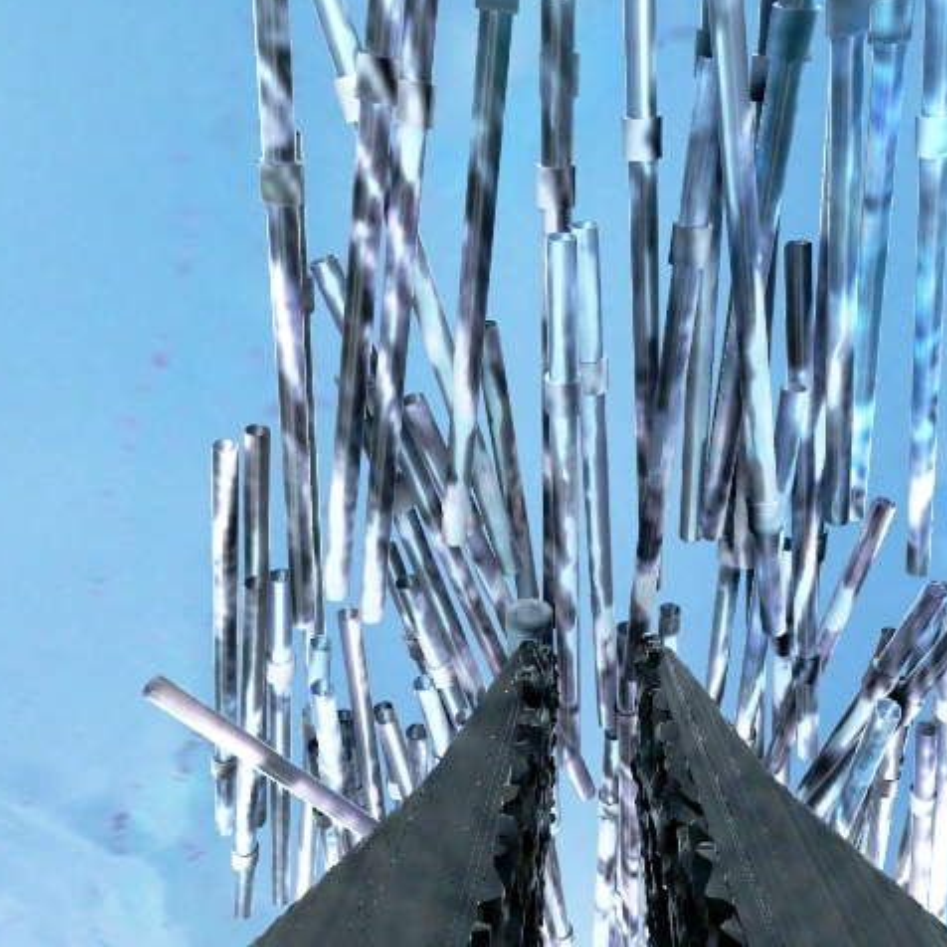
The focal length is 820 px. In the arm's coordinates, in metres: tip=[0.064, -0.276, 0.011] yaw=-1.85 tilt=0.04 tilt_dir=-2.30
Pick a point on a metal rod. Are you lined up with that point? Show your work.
Metal rod: pixel (275, 36)
Where the gripper would land: (588, 607)
Offset right in the image ≈ -0.030 m
Offset up in the image ≈ 0.075 m
Image right, in the arm's axes = (cos(yaw), sin(yaw)) = (cos(-1.85), sin(-1.85)) = (-0.276, -0.961)
Image up, in the arm's axes = (-sin(yaw), cos(yaw)) = (0.961, -0.276)
Move = offset right × image right + offset up × image up = -0.030 × (-0.276, -0.961) + 0.075 × (0.961, -0.276) = (0.080, 0.008) m
Goal = tip + move = (0.064, -0.276) + (0.080, 0.008) = (0.144, -0.268) m
Distance to move = √(0.080² + 0.008²) = 0.080 m
Lined up (within 0.02 m)? 0.080 ≥ 0.02, so no
